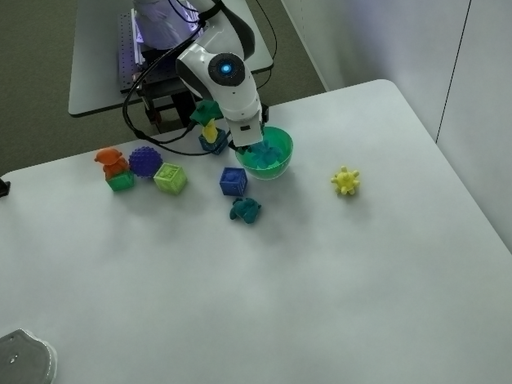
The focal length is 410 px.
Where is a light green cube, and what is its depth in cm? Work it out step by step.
Location: (175, 175)
Endpoints: (158, 170), (182, 186)
Size in the image = sqrt((182 - 158)^2 + (186 - 170)^2) = 29 px
True size ≈ 7.5 cm
Distance = focal length * true size / size in the image = 410 * 7.5 / 29 = 106.0 cm
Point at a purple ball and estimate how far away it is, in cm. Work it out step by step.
Location: (151, 161)
Endpoints: (135, 173), (154, 149)
Size in the image = sqrt((154 - 135)^2 + (173 - 149)^2) = 31 px
True size ≈ 8.1 cm
Distance = focal length * true size / size in the image = 410 * 8.1 / 31 = 107.1 cm
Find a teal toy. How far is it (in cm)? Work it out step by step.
Location: (247, 212)
Endpoints: (232, 206), (257, 213)
Size in the image = sqrt((257 - 232)^2 + (213 - 206)^2) = 26 px
True size ≈ 6.4 cm
Distance = focal length * true size / size in the image = 410 * 6.4 / 26 = 100.9 cm
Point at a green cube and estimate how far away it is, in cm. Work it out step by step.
Location: (128, 181)
Endpoints: (108, 184), (133, 177)
Size in the image = sqrt((133 - 108)^2 + (184 - 177)^2) = 26 px
True size ≈ 6.6 cm
Distance = focal length * true size / size in the image = 410 * 6.6 / 26 = 104.1 cm
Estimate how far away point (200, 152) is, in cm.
118.9
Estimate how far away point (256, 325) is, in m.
0.866
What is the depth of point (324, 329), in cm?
85.3
